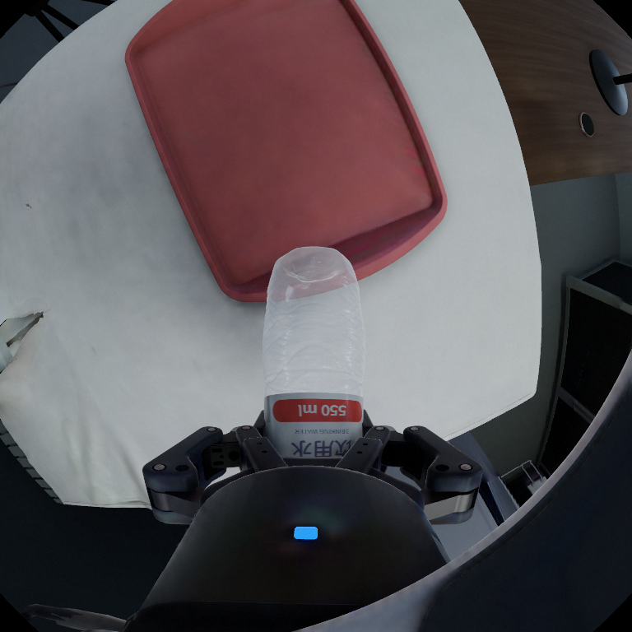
what is distance of the spot at pixel (546,340) to the camera
(Unit: cm) Format: JSON
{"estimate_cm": 128.7}
I'd like the distance from the camera to the clear plastic bottle at (295,345). (Unit: cm) Format: JSON
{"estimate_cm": 16.8}
Can you estimate how far the spot at pixel (532,507) is from the clear plastic bottle at (295,345) (cm)? Format: JSON
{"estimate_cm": 15.7}
